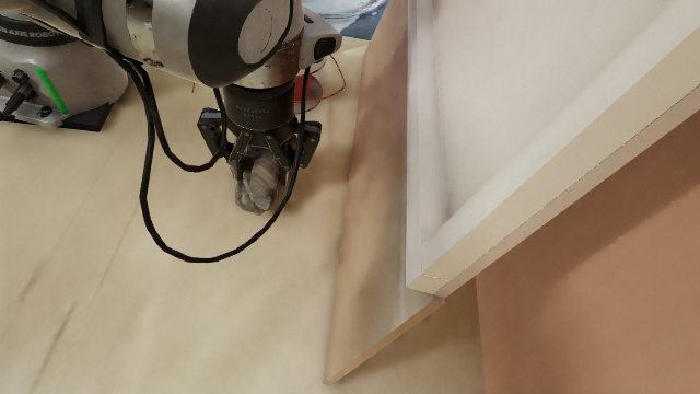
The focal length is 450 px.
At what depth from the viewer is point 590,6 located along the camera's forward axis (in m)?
0.22

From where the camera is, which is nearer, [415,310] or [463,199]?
[463,199]

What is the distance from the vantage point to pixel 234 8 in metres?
0.28

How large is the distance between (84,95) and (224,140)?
14.07 inches

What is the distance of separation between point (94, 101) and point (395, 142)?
1.475 feet

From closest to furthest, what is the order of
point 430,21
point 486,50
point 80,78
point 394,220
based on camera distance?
point 486,50, point 394,220, point 430,21, point 80,78

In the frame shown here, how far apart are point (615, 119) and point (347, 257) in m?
0.39

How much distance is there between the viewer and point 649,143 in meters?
0.17

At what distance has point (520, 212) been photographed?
0.22 meters

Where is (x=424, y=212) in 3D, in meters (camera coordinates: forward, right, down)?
(0.307, 0.051, 0.011)

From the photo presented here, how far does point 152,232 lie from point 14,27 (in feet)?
1.25

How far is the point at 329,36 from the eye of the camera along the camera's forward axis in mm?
450

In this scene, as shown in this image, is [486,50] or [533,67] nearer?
[533,67]

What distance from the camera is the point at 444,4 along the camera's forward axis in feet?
1.49

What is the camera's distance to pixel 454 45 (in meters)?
0.39

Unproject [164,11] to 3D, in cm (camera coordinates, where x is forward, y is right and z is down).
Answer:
(27.4, -11.3, -11.3)

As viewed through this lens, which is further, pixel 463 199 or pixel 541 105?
pixel 463 199

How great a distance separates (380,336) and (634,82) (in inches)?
10.57

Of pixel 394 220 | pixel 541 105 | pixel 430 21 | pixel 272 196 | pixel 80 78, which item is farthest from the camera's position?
pixel 80 78

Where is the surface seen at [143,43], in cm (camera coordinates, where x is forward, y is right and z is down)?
(29.2, -13.4, -10.0)

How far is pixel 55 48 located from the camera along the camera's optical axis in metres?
0.57

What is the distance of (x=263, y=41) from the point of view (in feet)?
1.05

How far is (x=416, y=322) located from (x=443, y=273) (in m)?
0.07
